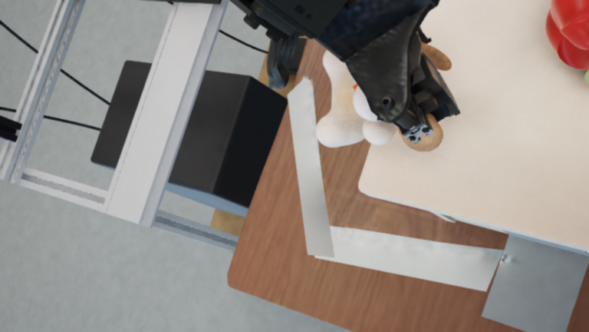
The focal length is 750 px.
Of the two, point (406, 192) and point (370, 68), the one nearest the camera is point (370, 68).
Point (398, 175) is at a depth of 39 centimeters.
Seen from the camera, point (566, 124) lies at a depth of 35 centimeters.
